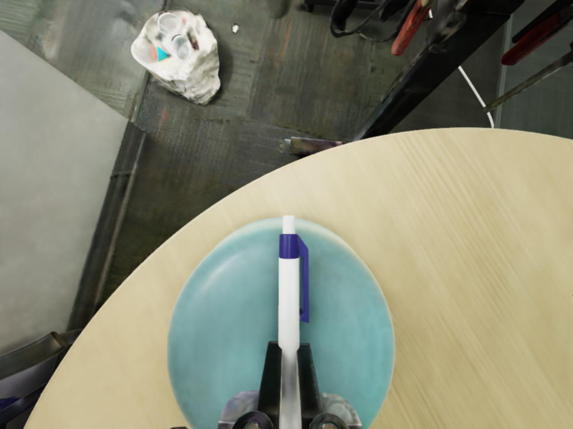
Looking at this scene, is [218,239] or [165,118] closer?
[218,239]

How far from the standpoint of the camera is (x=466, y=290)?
0.577 feet

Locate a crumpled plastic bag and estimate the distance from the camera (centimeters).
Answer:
(173, 46), 83.6 centimeters

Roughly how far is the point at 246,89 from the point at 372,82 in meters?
0.670

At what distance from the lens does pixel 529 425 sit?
166mm

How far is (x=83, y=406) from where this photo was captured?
16.5cm

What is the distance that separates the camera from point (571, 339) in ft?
0.567

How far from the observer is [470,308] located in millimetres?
175

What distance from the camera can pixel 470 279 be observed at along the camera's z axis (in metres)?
0.177

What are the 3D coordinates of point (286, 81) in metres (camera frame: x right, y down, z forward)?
(0.001, -0.702, 0.982)

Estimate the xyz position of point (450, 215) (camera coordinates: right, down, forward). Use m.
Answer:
(0.161, 0.001, 0.182)

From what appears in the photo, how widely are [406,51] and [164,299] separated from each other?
4.856ft

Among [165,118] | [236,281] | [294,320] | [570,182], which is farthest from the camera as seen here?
[165,118]

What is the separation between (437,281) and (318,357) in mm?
146

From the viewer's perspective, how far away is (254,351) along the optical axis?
0.342 ft

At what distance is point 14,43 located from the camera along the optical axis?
498 mm

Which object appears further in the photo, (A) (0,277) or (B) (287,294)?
(A) (0,277)

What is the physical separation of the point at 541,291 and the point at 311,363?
252 mm
